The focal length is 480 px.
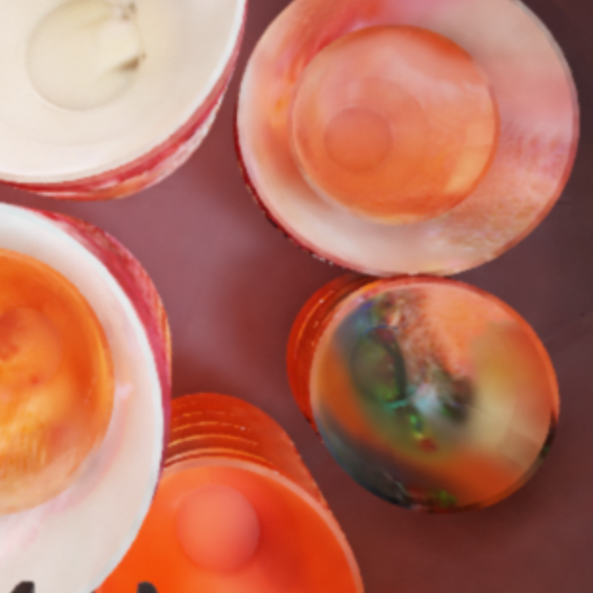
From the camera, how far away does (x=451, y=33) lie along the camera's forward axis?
304 millimetres

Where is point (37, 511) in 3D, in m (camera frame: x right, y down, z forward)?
(-0.121, 0.097, 0.214)

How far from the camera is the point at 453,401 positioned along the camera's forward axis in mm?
324

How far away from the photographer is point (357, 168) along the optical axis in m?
0.33

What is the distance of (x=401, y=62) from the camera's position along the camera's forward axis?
30.5 centimetres

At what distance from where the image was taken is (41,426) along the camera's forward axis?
0.722ft

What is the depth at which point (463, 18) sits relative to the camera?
0.967ft

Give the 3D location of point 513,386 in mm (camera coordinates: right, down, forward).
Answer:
(90, 35, 306)

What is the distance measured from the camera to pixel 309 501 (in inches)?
9.16

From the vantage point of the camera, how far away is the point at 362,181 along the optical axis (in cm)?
32.9

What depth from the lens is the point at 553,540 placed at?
0.29 metres
